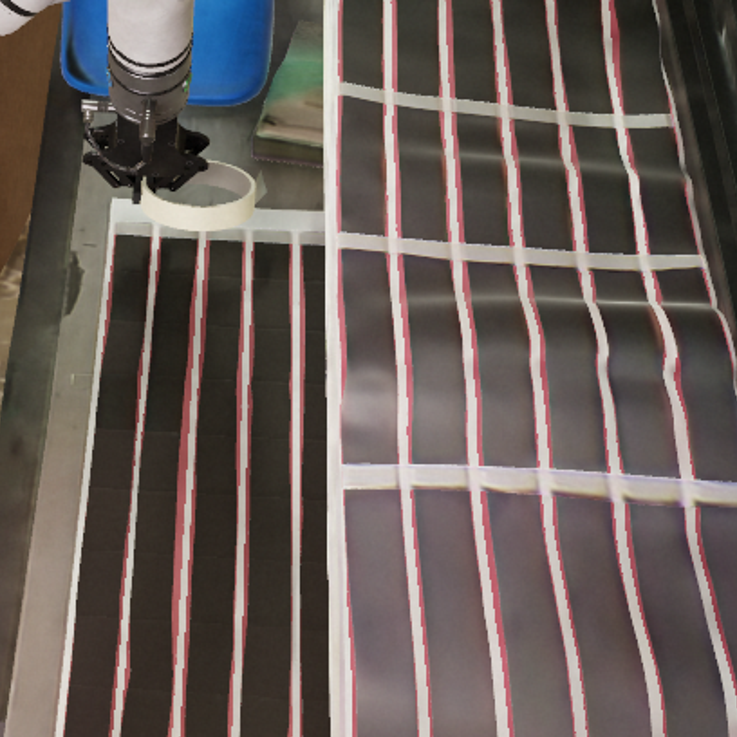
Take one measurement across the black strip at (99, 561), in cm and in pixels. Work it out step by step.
Real size ≈ 2.8 cm
Endpoints: (79, 560), (122, 564)
Size in pixels = sqrt((122 - 79)^2 + (564 - 560)^2) = 43 px
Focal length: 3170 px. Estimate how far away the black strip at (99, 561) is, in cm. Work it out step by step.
Distance = focal length * real size / size in pixels = 3170 * 2.8 / 43 = 206.4 cm
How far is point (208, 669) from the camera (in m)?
1.937
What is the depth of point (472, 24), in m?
2.014
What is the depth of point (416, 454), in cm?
158.1
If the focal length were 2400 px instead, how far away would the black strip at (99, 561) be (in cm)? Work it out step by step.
Distance = focal length * real size / size in pixels = 2400 * 2.8 / 43 = 156.3 cm
